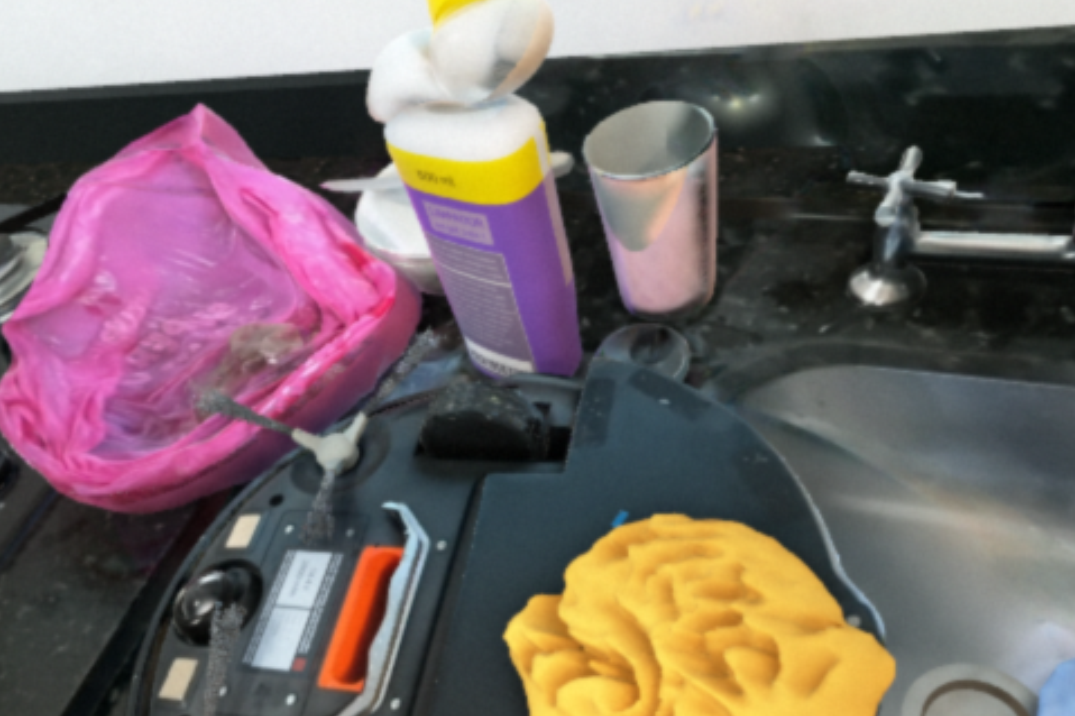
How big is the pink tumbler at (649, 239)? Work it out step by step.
Actual size ≈ 13.3 cm
Edge pixels: (649, 103), (649, 320)
Apparent size = 320 - 103 = 217 px
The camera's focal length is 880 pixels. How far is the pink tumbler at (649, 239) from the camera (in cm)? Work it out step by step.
Distance from the camera = focal length * actual size / apparent size = 880 * 13.3 / 217 = 53.9 cm
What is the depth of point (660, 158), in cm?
55.6
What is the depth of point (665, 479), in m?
0.42
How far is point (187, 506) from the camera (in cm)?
56.2
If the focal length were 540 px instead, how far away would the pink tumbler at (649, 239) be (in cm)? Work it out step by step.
Distance from the camera = focal length * actual size / apparent size = 540 * 13.3 / 217 = 33.1 cm
